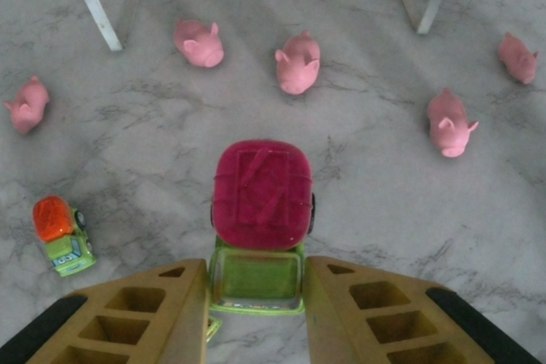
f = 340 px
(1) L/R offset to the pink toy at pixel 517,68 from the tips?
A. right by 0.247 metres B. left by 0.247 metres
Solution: A.
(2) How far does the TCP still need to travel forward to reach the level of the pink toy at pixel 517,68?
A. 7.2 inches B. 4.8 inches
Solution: A.
